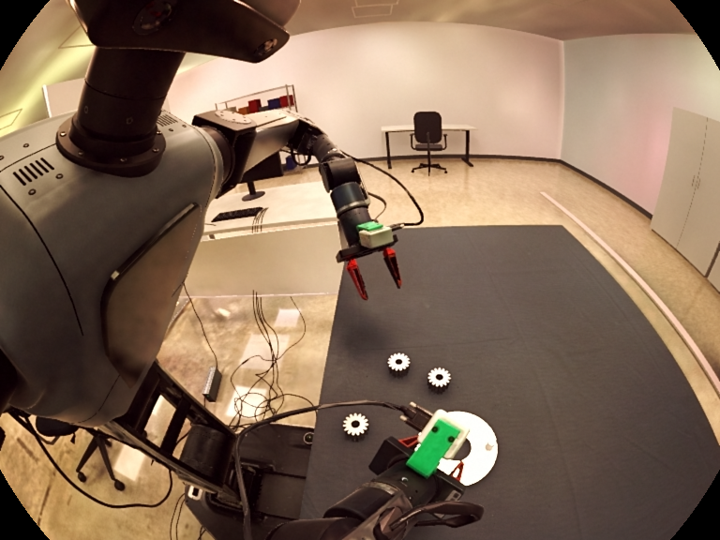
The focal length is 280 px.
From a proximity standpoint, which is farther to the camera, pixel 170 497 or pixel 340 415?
pixel 170 497

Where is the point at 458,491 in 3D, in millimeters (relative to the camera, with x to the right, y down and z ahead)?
(100, 223, 212)

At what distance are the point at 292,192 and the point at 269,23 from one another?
6.546 feet

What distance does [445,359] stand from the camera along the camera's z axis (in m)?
0.544

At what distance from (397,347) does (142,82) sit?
59.4cm

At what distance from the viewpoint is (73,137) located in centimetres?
10.1

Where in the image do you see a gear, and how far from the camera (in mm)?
[361,430], 414 mm

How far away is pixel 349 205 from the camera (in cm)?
48.9

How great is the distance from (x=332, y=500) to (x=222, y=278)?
4.859 feet

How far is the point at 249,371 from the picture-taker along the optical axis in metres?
1.628

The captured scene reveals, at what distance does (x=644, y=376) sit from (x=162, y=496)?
200.3 cm

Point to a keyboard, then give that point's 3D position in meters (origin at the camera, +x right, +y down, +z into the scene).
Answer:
(222, 217), at (-0.926, -0.351, 1.738)

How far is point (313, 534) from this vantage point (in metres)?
0.119

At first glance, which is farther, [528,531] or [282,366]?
[282,366]

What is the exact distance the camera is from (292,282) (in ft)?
5.020

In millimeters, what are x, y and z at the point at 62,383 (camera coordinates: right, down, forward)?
(-199, 76, 102)

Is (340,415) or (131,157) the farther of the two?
(340,415)

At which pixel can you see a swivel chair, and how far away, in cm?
(99, 439), 98.5 cm

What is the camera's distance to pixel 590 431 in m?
0.336

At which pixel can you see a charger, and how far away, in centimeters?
(209, 386), 142.4 centimeters

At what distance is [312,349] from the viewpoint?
1754 mm
